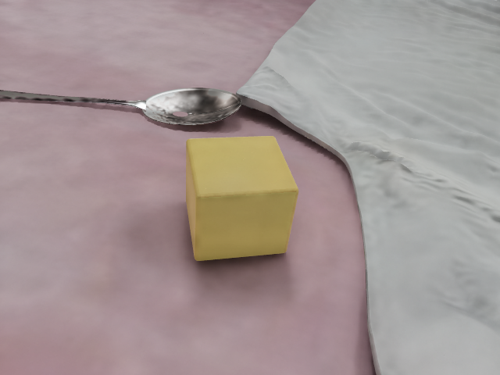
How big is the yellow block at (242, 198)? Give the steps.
Real span ~ 4.6 cm
Endpoints: (240, 136), (244, 256)
Span in the image = sqrt((244 - 240)**2 + (256 - 136)**2) = 120 px
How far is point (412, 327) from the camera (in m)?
0.148
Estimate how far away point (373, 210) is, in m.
0.195
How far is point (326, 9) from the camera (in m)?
0.405
